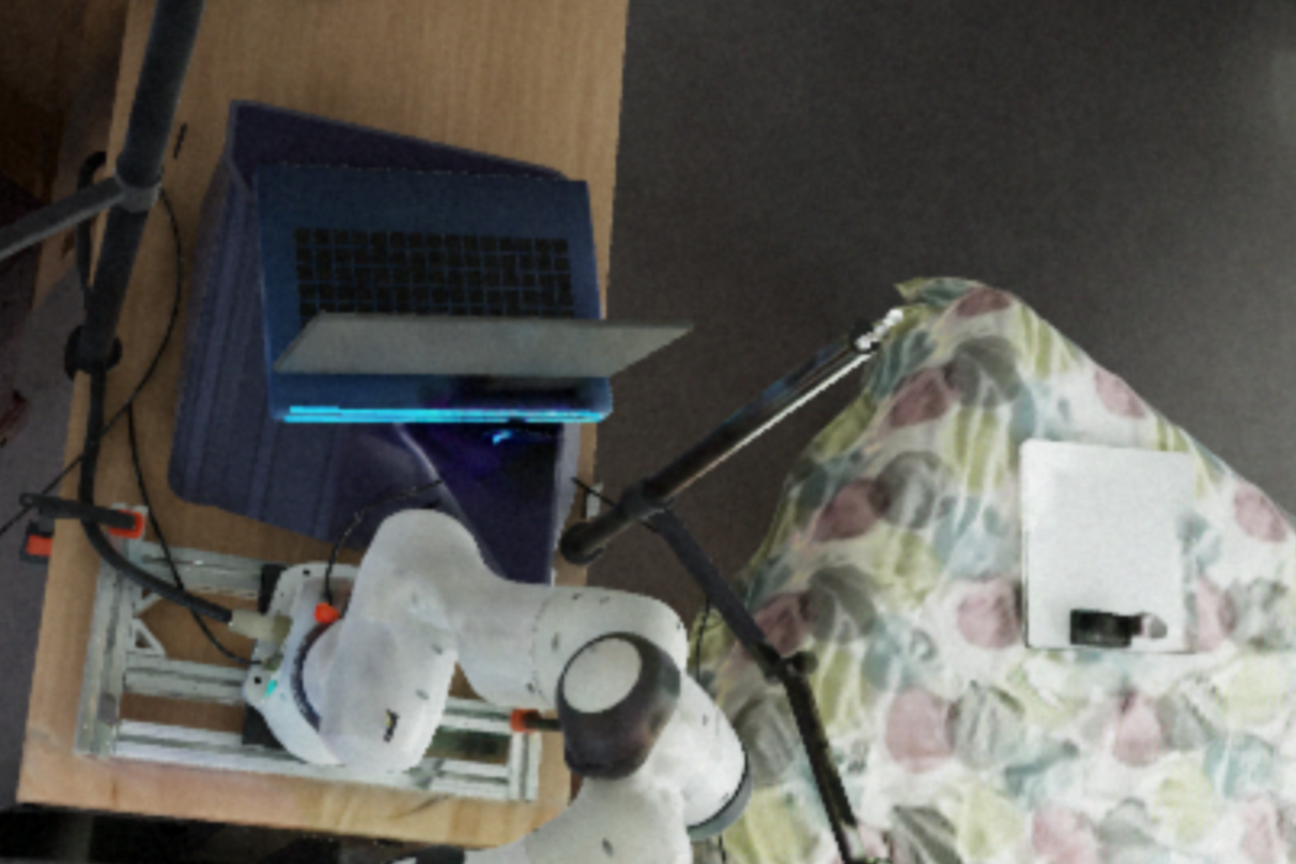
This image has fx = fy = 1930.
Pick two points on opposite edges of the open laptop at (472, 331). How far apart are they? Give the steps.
Physical size ≈ 27.6 cm
Edge pixels: (472, 174), (472, 421)
Size in the image = 421 - 174 = 247 px
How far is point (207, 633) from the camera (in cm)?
206.1
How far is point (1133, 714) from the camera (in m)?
2.956
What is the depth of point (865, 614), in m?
2.820
